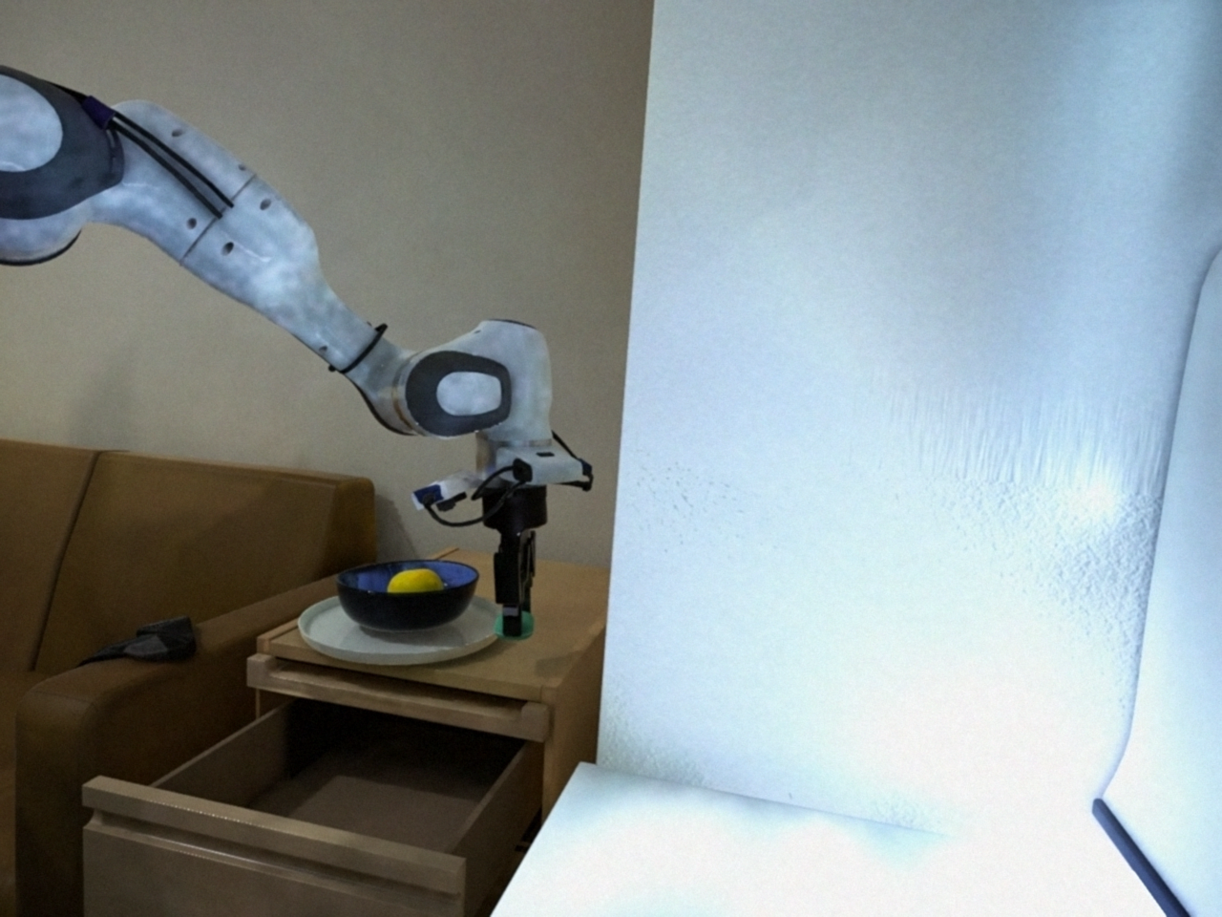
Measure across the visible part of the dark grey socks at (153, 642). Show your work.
True size ≈ 12.7 cm
Edges: (95, 653), (193, 635)
Apparent size = √((193 − 95)² + (653 − 635)²) = 100 px
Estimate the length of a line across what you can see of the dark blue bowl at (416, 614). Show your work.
True size ≈ 16.7 cm
Edges: (337, 596), (473, 596)
Apparent size = 473 − 337 = 136 px
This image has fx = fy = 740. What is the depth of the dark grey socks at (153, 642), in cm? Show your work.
Distance = focal length × true size ÷ apparent size = 740 × 12.7 ÷ 100 = 94.0 cm
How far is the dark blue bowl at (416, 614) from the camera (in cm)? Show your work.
Distance = focal length × true size ÷ apparent size = 740 × 16.7 ÷ 136 = 90.9 cm
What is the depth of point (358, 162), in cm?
147.4
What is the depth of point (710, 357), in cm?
54.5
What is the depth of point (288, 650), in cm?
91.5
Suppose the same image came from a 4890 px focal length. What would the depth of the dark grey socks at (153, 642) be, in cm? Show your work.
Distance = focal length × true size ÷ apparent size = 4890 × 12.7 ÷ 100 = 621.0 cm
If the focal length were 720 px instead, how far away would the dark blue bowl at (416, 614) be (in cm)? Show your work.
Distance = focal length × true size ÷ apparent size = 720 × 16.7 ÷ 136 = 88.4 cm
